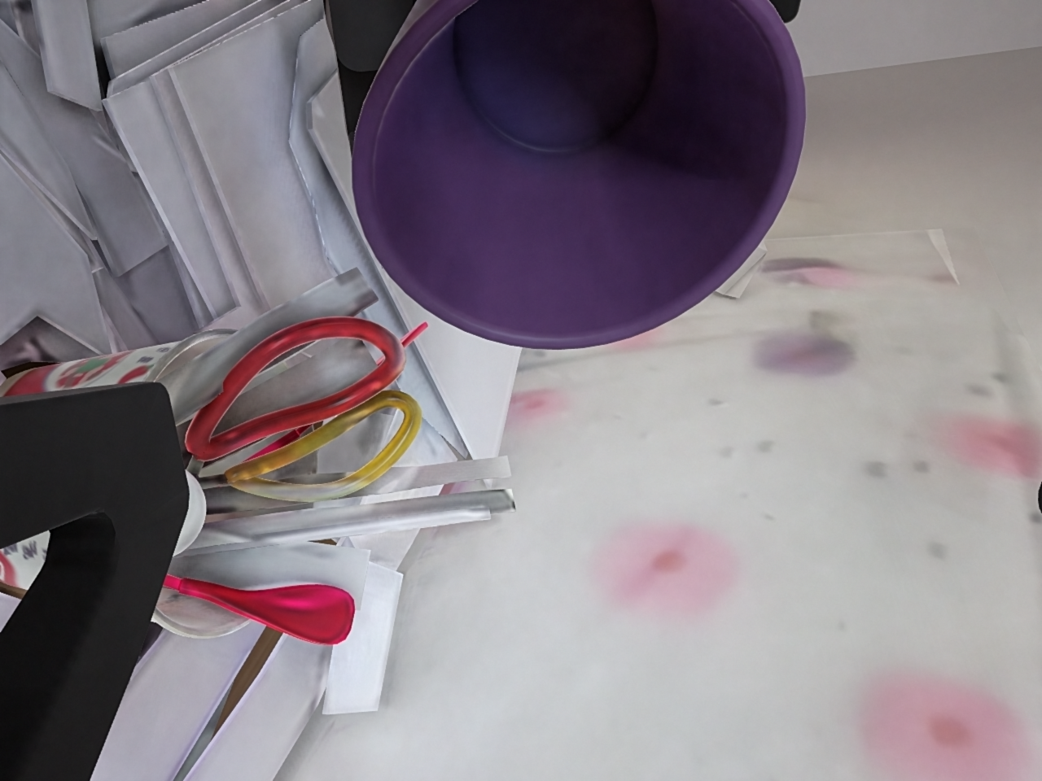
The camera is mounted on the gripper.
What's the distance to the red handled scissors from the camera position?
roughly 36.0 centimetres
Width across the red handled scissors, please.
roughly 9.2 centimetres
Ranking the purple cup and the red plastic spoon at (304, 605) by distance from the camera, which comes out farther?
the red plastic spoon
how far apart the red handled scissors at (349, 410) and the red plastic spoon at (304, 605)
roughly 8.6 centimetres
